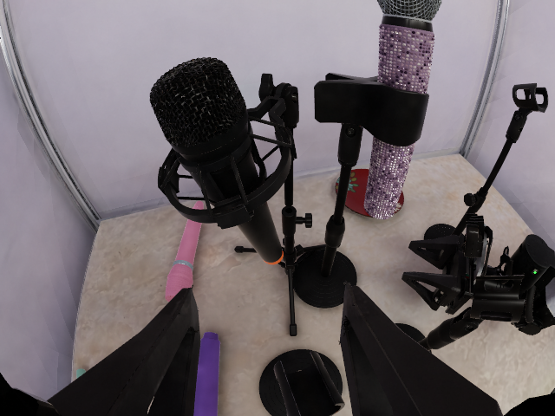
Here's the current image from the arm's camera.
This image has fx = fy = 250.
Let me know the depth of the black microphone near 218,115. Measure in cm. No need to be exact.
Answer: 11
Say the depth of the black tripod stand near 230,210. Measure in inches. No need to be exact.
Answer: 5
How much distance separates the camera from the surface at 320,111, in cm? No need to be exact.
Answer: 19
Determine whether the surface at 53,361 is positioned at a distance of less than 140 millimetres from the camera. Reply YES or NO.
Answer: NO
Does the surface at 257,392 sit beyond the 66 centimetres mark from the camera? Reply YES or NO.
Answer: NO
